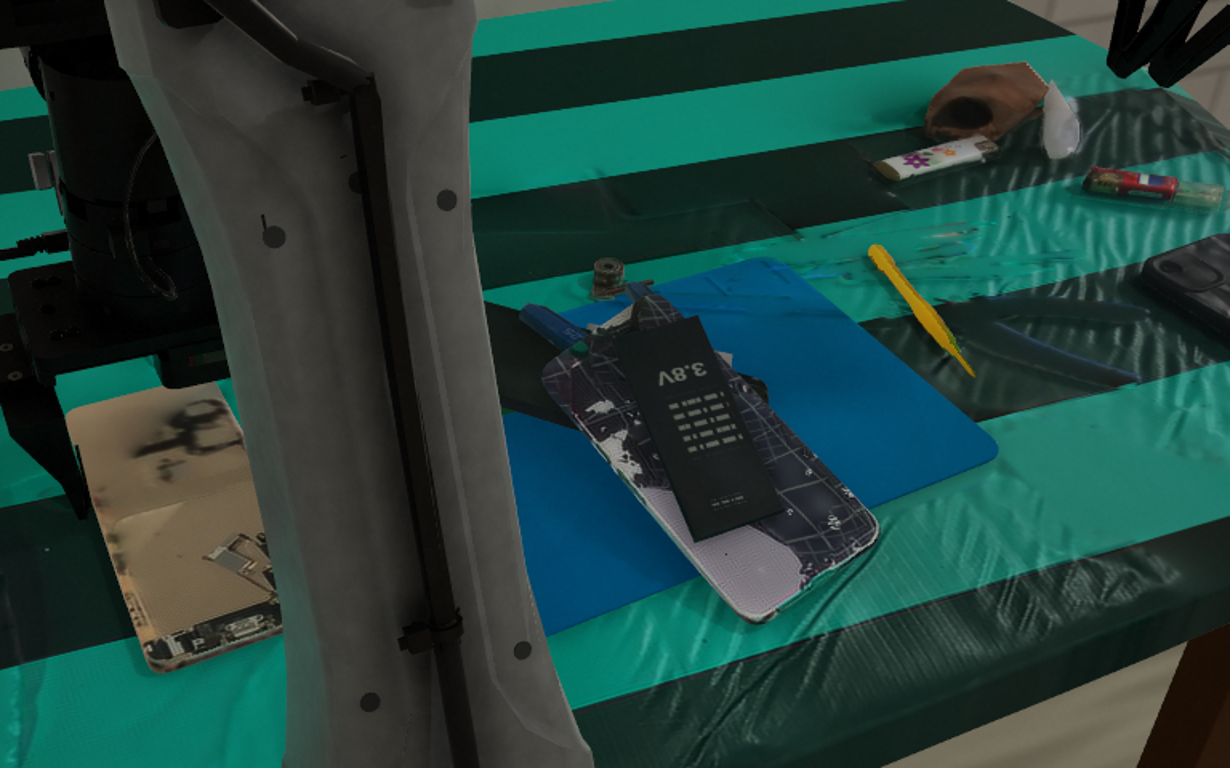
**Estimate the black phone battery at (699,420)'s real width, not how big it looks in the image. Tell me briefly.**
I'd estimate 4.2 cm.

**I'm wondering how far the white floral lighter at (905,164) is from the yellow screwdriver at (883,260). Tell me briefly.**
Estimated: 11.3 cm.

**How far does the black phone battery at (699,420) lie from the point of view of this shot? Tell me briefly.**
I'd say 64.6 cm.

